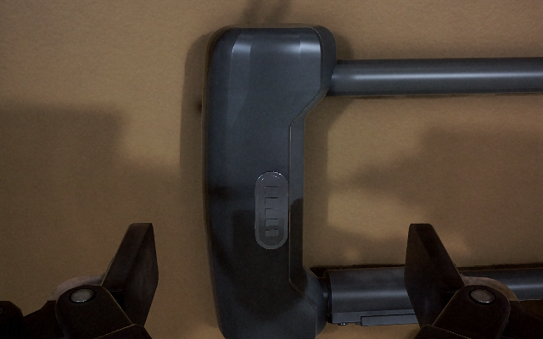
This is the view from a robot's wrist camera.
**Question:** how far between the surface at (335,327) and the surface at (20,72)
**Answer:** approx 0.186 meters

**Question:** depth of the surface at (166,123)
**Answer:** Around 0.243 meters.

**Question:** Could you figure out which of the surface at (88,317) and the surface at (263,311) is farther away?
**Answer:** It would be the surface at (263,311).

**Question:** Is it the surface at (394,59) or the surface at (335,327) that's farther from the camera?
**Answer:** The surface at (335,327), by depth.

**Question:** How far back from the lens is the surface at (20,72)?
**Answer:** The depth is 0.237 meters.

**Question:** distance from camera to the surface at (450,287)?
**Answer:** 0.132 meters.

